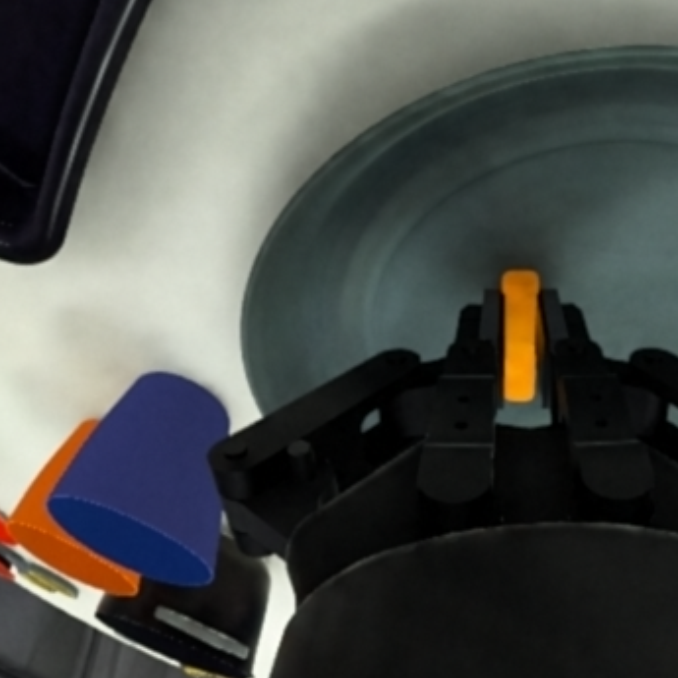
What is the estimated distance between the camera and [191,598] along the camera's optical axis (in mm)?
364

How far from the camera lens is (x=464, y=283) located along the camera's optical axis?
0.659ft

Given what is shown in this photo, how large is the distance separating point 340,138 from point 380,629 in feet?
0.494

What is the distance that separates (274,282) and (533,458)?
0.333 feet

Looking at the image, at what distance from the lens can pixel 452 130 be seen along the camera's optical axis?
0.160m

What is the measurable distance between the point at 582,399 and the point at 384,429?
0.055m

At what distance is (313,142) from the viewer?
18.1 cm

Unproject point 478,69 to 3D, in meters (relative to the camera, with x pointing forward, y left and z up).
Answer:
(0.152, -0.037, 0.074)

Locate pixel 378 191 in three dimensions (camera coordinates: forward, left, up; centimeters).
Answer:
(18.0, -1.1, 4.4)

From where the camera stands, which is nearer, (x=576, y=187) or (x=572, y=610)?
(x=572, y=610)

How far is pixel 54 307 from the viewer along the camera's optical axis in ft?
0.901

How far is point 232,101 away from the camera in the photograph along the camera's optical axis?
0.581 feet

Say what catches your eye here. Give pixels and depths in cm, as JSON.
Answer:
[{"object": "blue cup", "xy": [124, 480], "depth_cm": 23.1}]

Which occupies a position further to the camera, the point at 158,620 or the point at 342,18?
the point at 158,620

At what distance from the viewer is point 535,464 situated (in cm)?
10.8

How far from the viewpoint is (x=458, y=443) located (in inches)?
4.25

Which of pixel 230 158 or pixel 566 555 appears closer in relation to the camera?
pixel 566 555

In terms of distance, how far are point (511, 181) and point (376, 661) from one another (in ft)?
0.482
